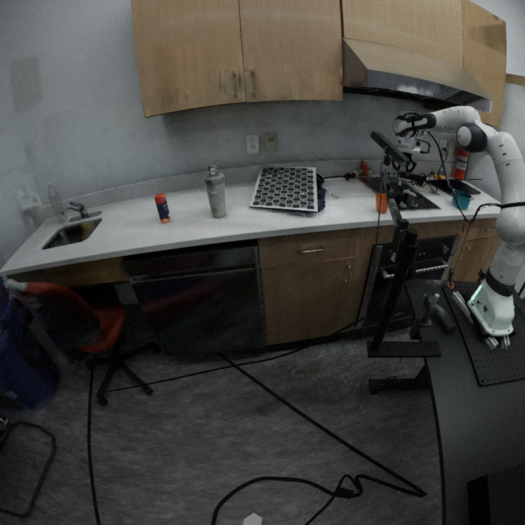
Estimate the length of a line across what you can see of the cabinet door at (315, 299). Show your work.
Actual size ≈ 45.9 cm
Endpoints: (263, 306), (348, 295)
Apparent size = √((348 - 263)² + (306 - 295)²) = 86 px
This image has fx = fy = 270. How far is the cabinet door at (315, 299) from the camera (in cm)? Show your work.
Distance from the camera = focal length × actual size / apparent size = 270 × 45.9 / 86 = 144.1 cm
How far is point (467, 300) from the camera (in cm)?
76.8
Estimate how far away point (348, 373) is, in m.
1.44
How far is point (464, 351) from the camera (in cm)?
66.3
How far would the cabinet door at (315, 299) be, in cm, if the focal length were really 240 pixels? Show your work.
Distance from the camera = focal length × actual size / apparent size = 240 × 45.9 / 86 = 128.1 cm
